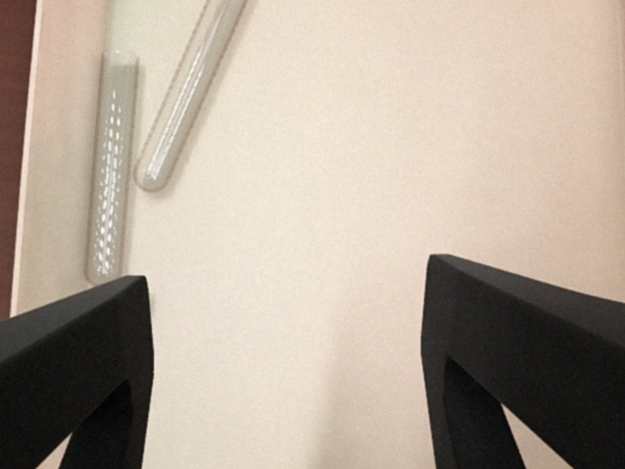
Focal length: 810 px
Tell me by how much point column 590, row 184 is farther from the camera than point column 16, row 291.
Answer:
3.7 cm
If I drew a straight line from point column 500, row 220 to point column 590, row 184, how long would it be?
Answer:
2.9 cm
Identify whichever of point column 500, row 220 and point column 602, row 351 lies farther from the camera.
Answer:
point column 500, row 220
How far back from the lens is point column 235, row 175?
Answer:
25.1 cm
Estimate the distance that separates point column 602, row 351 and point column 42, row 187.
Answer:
19.5 cm
